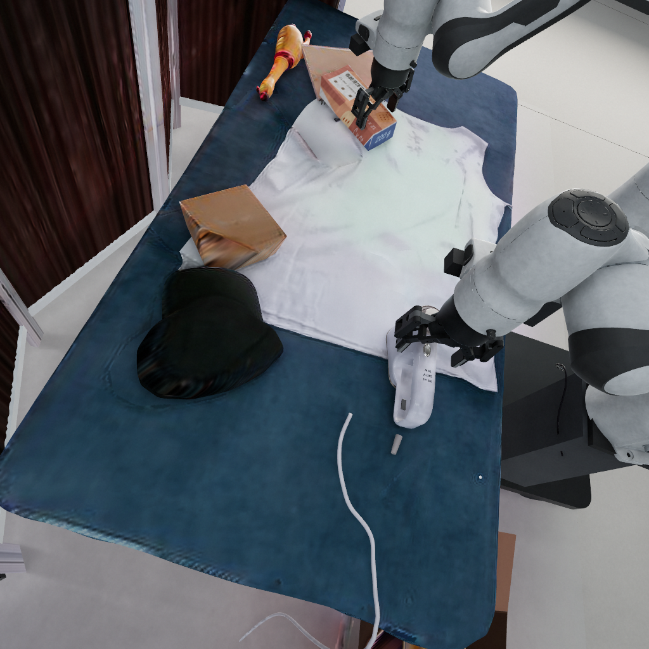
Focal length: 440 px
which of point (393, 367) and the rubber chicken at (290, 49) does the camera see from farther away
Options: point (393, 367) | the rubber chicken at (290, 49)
the rubber chicken at (290, 49)
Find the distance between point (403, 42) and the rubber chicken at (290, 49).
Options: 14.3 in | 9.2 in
14.3 in
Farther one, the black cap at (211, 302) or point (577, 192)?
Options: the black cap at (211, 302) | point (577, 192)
the black cap at (211, 302)
